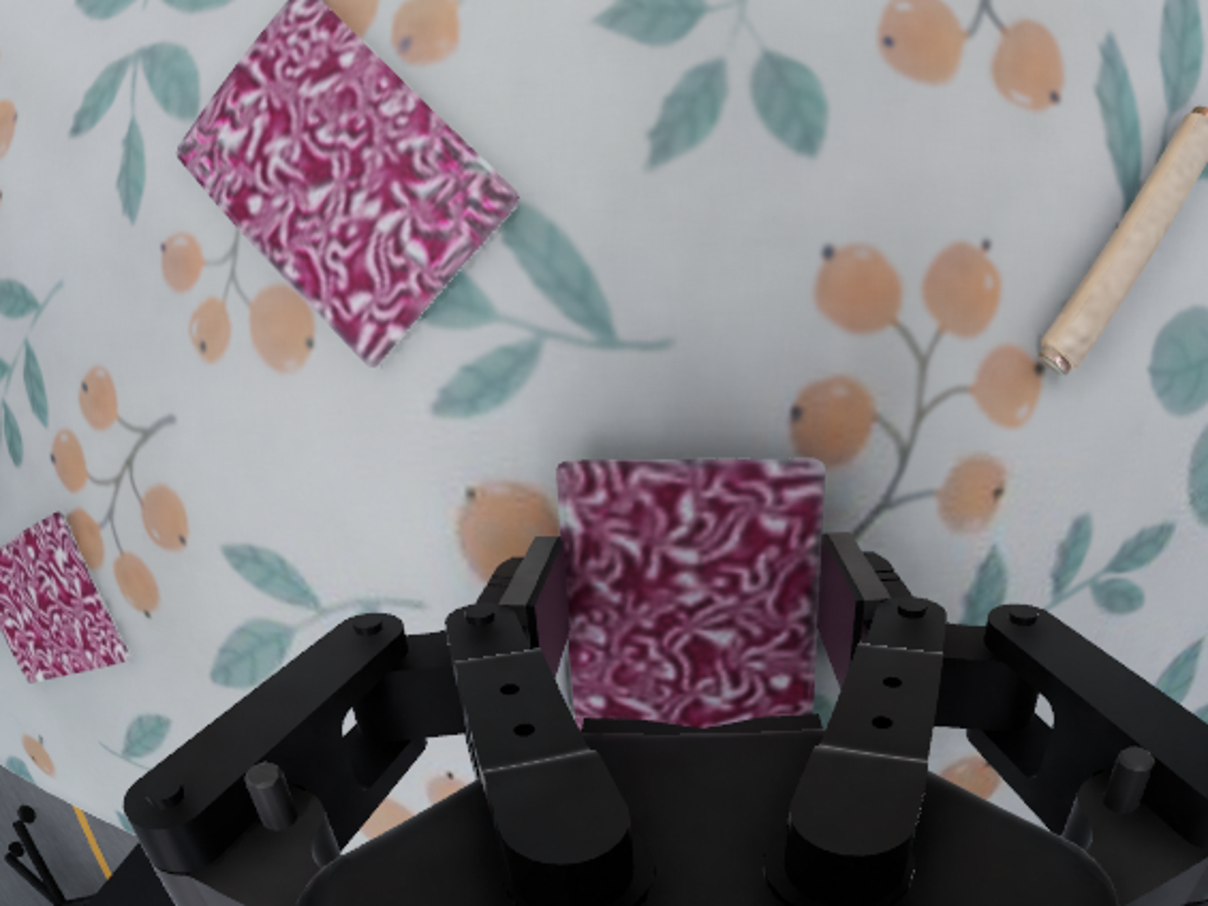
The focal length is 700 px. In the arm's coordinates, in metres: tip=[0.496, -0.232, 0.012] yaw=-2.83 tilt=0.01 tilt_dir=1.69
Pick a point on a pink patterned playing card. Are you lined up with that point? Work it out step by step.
Pink patterned playing card: pixel (41, 633)
Spot straight below the gripper: (692, 549)
Gap right in the picture ≈ -0.249 m
Gap up in the picture ≈ -0.051 m
Picture right, in the arm's axes = (cos(yaw), sin(yaw)) = (cos(-2.83), sin(-2.83)) = (-0.952, -0.307)
Picture up, in the arm's axes = (-sin(yaw), cos(yaw)) = (0.307, -0.952)
Move = gap right × picture right + gap up × picture up = -0.249 × (-0.952, -0.307) + (-0.051) × (0.307, -0.952) = (0.221, 0.125) m
New position = tip + move = (0.496, -0.232) + (0.221, 0.125) = (0.717, -0.107) m
Distance to move = √(0.221² + 0.125²) = 0.254 m
Lined up (within 0.02 m)? 0.254 ≥ 0.02, so no
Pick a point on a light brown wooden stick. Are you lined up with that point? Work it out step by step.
Light brown wooden stick: pixel (1164, 195)
Spot straight below the gripper: (692, 549)
Gap right in the picture ≈ 0.119 m
Gap up in the picture ≈ 0.090 m
Picture right, in the arm's axes = (cos(yaw), sin(yaw)) = (cos(-2.83), sin(-2.83)) = (-0.952, -0.307)
Picture up, in the arm's axes = (-sin(yaw), cos(yaw)) = (0.307, -0.952)
Move = gap right × picture right + gap up × picture up = 0.119 × (-0.952, -0.307) + 0.090 × (0.307, -0.952) = (-0.086, -0.122) m
New position = tip + move = (0.496, -0.232) + (-0.086, -0.122) = (0.410, -0.354) m
Distance to move = √((-0.086)² + (-0.122)²) = 0.149 m
Lined up (within 0.02 m)? 0.149 ≥ 0.02, so no
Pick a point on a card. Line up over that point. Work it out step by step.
Card: pixel (313, 169)
Spot straight below the gripper: (692, 549)
Gap right in the picture ≈ -0.092 m
Gap up in the picture ≈ 0.096 m
Picture right, in the arm's axes = (cos(yaw), sin(yaw)) = (cos(-2.83), sin(-2.83)) = (-0.952, -0.307)
Picture up, in the arm's axes = (-sin(yaw), cos(yaw)) = (0.307, -0.952)
Move = gap right × picture right + gap up × picture up = -0.092 × (-0.952, -0.307) + 0.096 × (0.307, -0.952) = (0.117, -0.063) m
New position = tip + move = (0.496, -0.232) + (0.117, -0.063) = (0.613, -0.295) m
Distance to move = √(0.117² + (-0.063)²) = 0.133 m
Lined up to begin with (within 0.02 m)? 0.133 ≥ 0.02, so no
